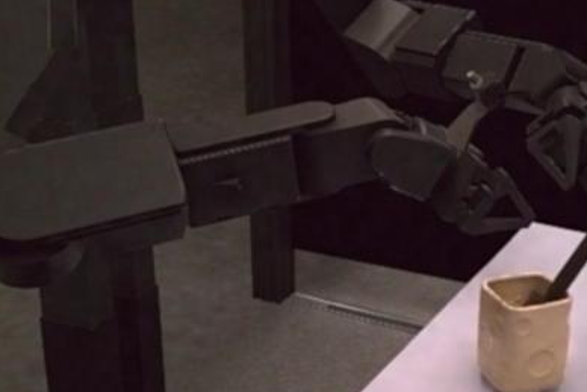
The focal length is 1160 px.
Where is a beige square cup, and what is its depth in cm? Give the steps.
Pixel: (524, 362)
Opposite edges: (478, 332), (570, 336)
Apparent span = √((570 - 478)² + (336 - 332)²) = 92 px
Physical span ≈ 10.2 cm
Depth = focal length · physical span / apparent span = 1160 · 10.2 / 92 = 128.6 cm
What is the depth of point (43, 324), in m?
1.467
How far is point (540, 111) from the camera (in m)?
1.428
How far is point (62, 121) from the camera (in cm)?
134.6
